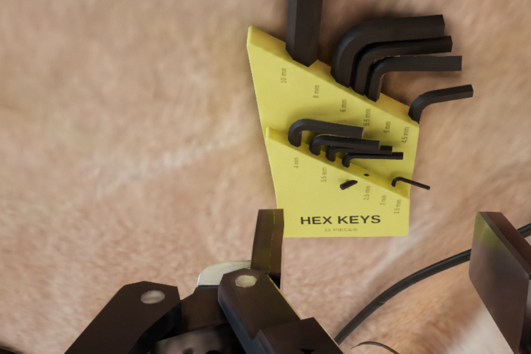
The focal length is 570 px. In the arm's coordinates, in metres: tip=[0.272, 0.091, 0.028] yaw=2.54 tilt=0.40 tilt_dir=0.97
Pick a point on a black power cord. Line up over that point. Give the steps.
Black power cord: pixel (408, 280)
Going straight down, the gripper lands at: (363, 165)
Error right in the image: about 0.024 m
Error up in the image: about -0.062 m
Image right, in the arm's axes = (cos(yaw), sin(yaw)) = (cos(2.54), sin(2.54)) = (-0.824, 0.566)
Image up, in the arm's axes = (-sin(yaw), cos(yaw)) = (-0.566, -0.824)
Move = error right * image right + error up * image up = 0.024 * (-0.824, 0.566) + (-0.062) * (-0.566, -0.824) = (0.015, 0.065) m
Target = tip + move = (0.272, 0.091) + (0.015, 0.065) = (0.287, 0.156) m
Length of the move = sqrt(0.015^2 + 0.065^2) = 0.067 m
Lined up already (within 0.02 m)? 0.067 >= 0.02, so no
